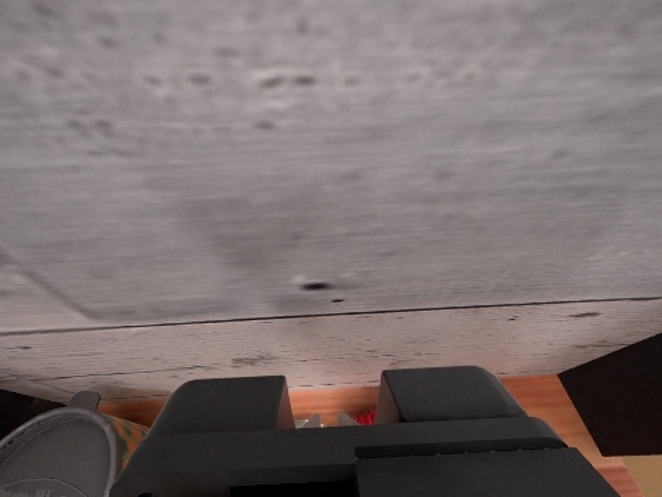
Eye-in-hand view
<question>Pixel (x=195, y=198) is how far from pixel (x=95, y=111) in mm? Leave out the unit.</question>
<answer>19</answer>
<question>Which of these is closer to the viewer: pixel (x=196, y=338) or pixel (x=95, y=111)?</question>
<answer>pixel (x=95, y=111)</answer>
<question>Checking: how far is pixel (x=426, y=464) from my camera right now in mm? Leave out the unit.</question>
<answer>35</answer>
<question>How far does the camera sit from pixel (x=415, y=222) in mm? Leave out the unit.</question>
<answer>65</answer>
